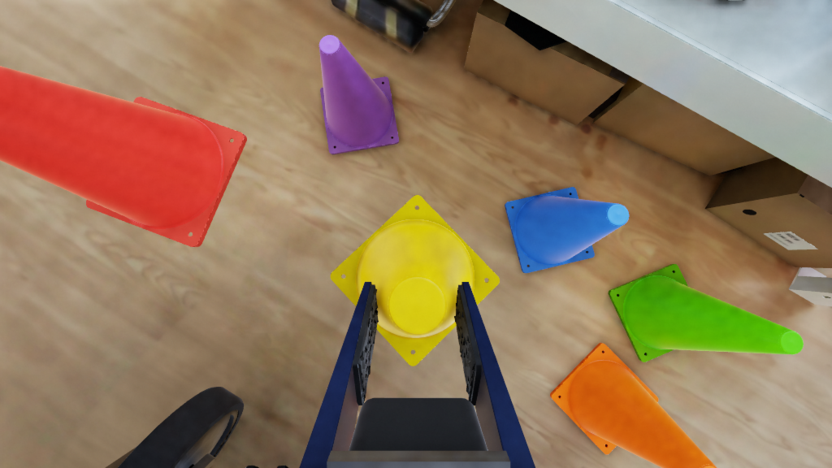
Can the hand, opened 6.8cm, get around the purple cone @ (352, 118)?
No
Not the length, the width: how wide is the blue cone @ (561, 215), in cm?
Approx. 12.8cm
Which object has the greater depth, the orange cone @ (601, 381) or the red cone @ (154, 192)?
The orange cone
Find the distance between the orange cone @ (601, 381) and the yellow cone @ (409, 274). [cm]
Approx. 46.9cm
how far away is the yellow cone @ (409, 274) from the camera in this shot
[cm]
Approx. 12.6cm
